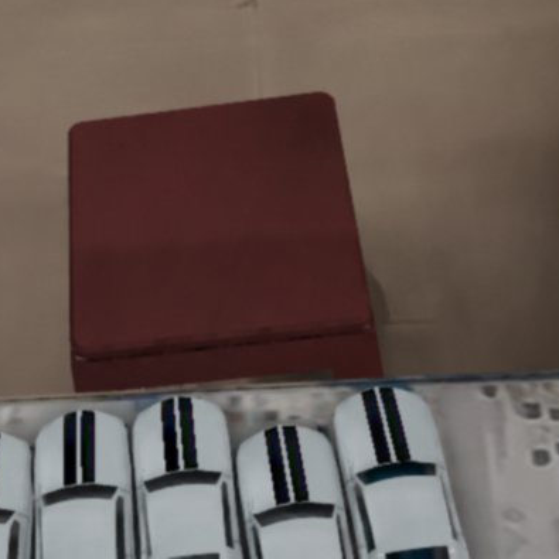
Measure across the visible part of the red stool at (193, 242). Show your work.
True size ≈ 26.8 cm
Endpoints: (69, 249), (358, 234)
Size in the image = √((358 − 69)² + (249 − 234)²) = 289 px
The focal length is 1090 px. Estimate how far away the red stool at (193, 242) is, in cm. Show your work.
Distance = focal length × true size ÷ size in the image = 1090 × 26.8 ÷ 289 = 101.1 cm
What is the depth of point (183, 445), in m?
0.574
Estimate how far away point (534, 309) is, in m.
1.420
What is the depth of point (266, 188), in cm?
103.8
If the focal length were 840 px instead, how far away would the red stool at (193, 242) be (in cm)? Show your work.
Distance = focal length × true size ÷ size in the image = 840 × 26.8 ÷ 289 = 77.9 cm
